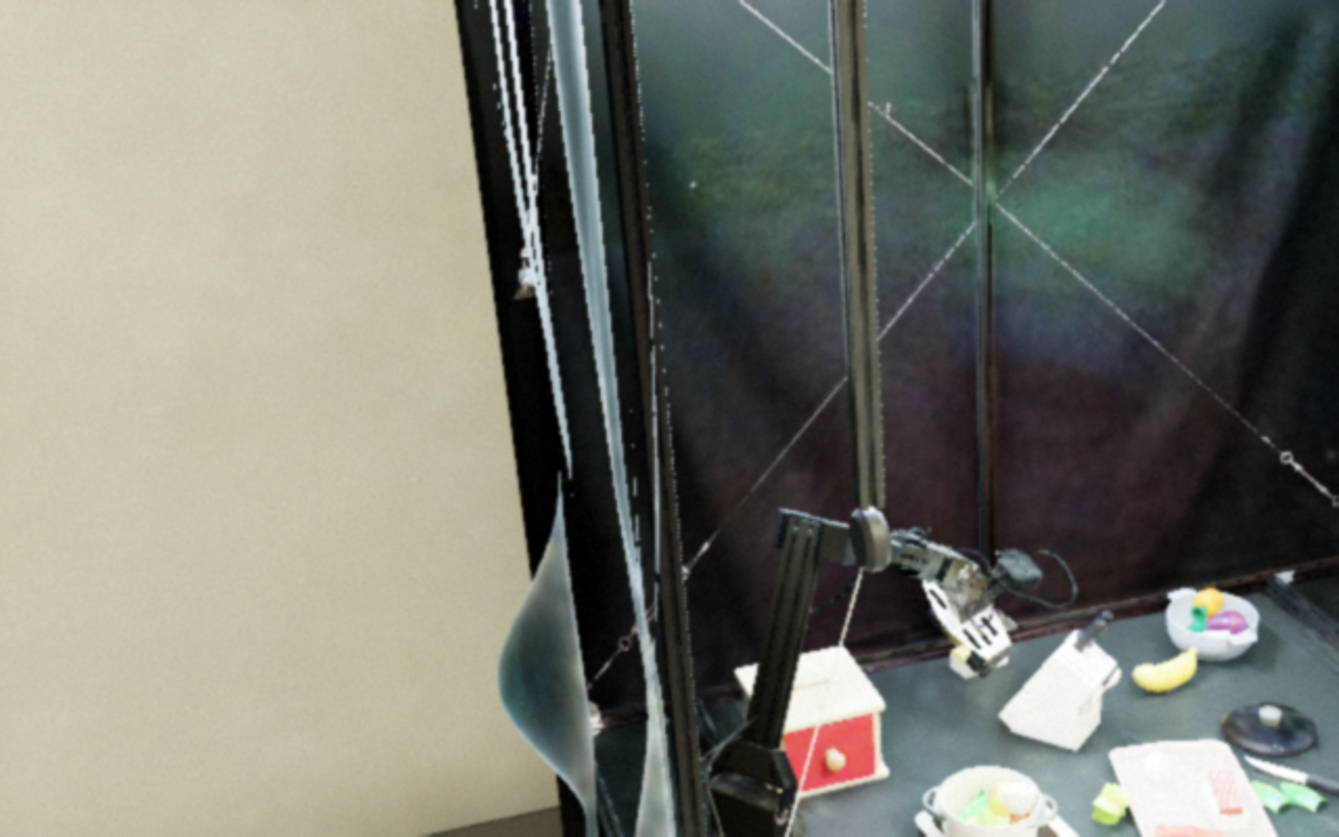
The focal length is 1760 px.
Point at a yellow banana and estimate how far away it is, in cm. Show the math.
Pixel: (1147, 681)
Edges: (1136, 684), (1196, 662)
Apparent size = √((1196 - 1136)² + (684 - 662)²) = 64 px
Real size ≈ 8.8 cm
Depth = focal length · real size / apparent size = 1760 · 8.8 / 64 = 242.0 cm
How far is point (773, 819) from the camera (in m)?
1.913
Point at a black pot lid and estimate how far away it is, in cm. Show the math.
Pixel: (1264, 727)
Edges: (1220, 730), (1317, 730)
Apparent size = 1317 - 1220 = 97 px
Real size ≈ 11.8 cm
Depth = focal length · real size / apparent size = 1760 · 11.8 / 97 = 214.1 cm
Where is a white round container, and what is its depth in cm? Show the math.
Pixel: (986, 779)
Edges: (923, 801), (1053, 801)
Apparent size = 1053 - 923 = 130 px
Real size ≈ 14.8 cm
Depth = focal length · real size / apparent size = 1760 · 14.8 / 130 = 200.4 cm
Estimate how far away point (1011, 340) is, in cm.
232.3
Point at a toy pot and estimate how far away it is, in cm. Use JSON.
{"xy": [1208, 651], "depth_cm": 236.3}
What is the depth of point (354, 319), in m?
2.877
